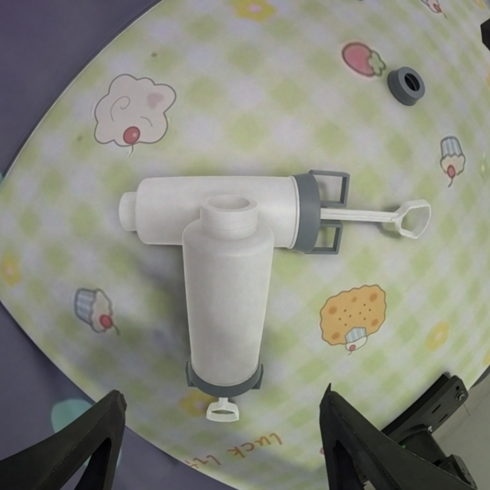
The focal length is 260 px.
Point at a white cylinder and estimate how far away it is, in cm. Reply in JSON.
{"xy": [233, 237], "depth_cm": 11.0}
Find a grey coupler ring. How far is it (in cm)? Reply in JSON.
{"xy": [397, 85], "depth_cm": 15.1}
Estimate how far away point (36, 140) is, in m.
0.18
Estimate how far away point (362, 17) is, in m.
0.15
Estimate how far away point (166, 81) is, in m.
0.17
